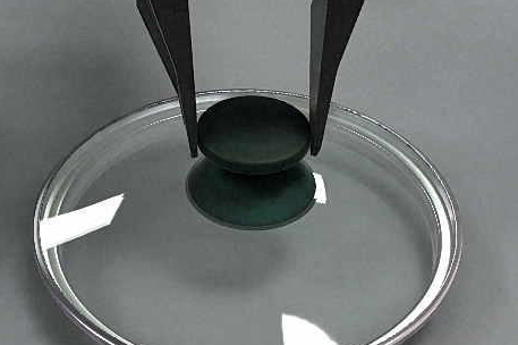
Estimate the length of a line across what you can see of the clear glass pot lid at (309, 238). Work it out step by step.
True size ≈ 19.3 cm
Opposite edges: (32, 238), (463, 238)
Apparent size = 463 − 32 = 431 px
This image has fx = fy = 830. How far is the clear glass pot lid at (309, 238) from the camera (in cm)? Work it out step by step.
Depth = focal length × true size ÷ apparent size = 830 × 19.3 ÷ 431 = 37.2 cm
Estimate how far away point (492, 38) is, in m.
0.608
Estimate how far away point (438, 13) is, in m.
0.637
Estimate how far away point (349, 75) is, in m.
0.551
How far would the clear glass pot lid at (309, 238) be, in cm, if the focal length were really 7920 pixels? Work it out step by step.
Depth = focal length × true size ÷ apparent size = 7920 × 19.3 ÷ 431 = 354.7 cm
